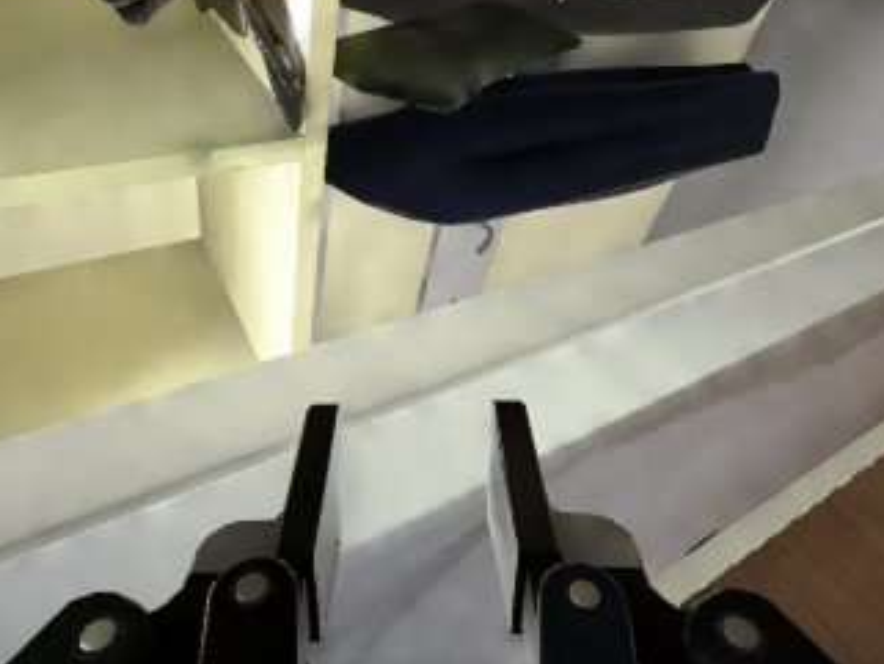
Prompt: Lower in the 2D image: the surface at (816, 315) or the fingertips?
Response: the fingertips

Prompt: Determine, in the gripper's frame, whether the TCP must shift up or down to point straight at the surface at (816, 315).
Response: down

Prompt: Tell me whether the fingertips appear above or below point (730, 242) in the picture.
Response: below

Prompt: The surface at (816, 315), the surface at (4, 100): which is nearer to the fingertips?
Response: the surface at (816, 315)

